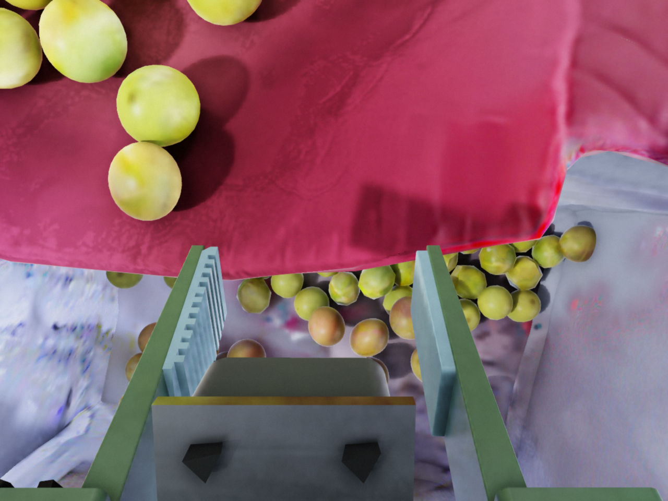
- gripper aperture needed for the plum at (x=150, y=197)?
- Approx. 1 in.
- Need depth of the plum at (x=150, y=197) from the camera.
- Approx. 9 in.
